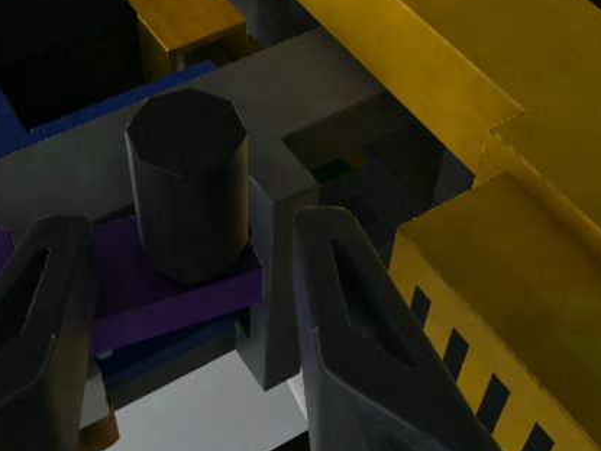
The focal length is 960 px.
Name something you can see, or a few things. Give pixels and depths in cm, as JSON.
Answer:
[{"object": "crank", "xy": [202, 167], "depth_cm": 8.8}]

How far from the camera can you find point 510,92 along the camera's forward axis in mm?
110

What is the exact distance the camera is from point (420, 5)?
11.9cm

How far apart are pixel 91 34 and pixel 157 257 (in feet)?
0.185

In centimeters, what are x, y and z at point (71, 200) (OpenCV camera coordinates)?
(-2.8, -0.3, 11.7)

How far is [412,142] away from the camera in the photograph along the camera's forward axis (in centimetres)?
18.4

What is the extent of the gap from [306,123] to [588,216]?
0.041 m

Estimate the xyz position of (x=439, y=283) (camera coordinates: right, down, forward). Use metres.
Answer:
(0.014, 0.006, 0.099)

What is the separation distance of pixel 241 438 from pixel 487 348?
54.7 cm

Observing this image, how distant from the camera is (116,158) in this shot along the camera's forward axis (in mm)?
122

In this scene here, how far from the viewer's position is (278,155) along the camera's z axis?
4.86 inches

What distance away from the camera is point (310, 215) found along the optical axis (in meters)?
0.094

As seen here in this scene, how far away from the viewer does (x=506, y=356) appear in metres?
0.094

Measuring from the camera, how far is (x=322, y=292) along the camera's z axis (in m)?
0.082
